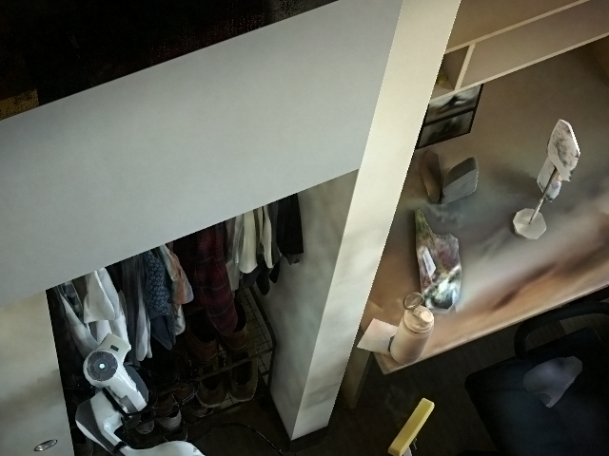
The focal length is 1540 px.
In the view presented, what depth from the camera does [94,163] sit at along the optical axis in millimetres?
2671

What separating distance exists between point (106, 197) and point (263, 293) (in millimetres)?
1604

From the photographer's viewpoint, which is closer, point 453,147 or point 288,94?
point 288,94

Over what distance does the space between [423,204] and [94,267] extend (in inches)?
69.84

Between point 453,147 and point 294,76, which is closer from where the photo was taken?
point 294,76

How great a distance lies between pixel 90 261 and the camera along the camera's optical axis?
3.026 m

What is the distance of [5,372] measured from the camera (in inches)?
135.87

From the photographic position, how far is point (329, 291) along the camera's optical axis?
151.52 inches

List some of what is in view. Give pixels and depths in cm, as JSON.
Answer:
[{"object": "shoe rack", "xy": [224, 369], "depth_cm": 461.8}, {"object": "cream water bottle", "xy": [411, 337], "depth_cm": 424.5}, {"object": "paper slip", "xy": [377, 343], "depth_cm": 444.2}]

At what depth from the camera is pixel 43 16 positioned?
139.20 inches

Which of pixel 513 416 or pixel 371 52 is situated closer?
pixel 371 52

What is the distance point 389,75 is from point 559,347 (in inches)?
82.67

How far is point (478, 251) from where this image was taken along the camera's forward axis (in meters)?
4.596

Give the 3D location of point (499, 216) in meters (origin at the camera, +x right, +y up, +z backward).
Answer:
(0.587, 0.036, -4.652)

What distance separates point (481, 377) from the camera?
4.706 meters

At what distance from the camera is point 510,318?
451.3cm

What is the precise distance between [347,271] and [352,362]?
1175 mm

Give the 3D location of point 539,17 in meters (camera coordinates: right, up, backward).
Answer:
(0.618, 0.556, -4.066)
